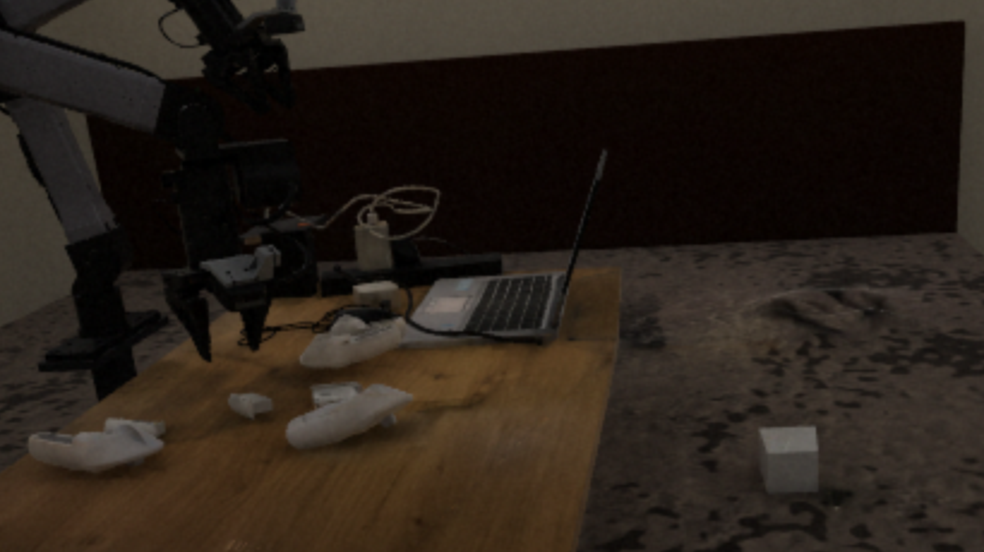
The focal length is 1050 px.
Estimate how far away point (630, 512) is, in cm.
132.1
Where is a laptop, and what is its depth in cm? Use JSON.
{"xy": [522, 315], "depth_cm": 141.9}
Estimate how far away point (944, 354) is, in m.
1.796
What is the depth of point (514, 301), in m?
1.495
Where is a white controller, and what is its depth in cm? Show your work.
Pixel: (320, 428)
Edges: (295, 448), (405, 393)
Size in pixels = √((405 − 295)² + (448 − 393)²) = 123 px
True size ≈ 12.4 cm
Distance = focal length × true size / size in pixels = 1050 × 12.4 / 123 = 105.9 cm
